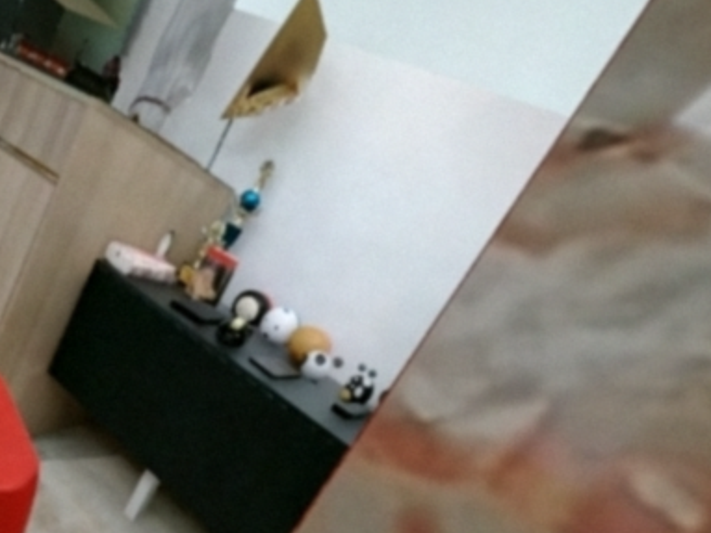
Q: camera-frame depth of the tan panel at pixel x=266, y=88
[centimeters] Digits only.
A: 134.2
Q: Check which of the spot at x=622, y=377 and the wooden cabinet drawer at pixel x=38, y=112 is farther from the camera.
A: wooden cabinet drawer at pixel x=38, y=112
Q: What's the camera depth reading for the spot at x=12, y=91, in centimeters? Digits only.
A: 92.3
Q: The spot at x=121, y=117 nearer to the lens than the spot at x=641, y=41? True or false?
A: False
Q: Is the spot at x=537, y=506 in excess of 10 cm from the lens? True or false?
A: True
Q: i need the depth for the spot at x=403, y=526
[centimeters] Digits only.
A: 17.9
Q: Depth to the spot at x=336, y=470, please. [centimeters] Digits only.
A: 18.7
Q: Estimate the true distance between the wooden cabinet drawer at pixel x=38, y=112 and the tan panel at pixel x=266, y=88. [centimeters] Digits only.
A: 63.7
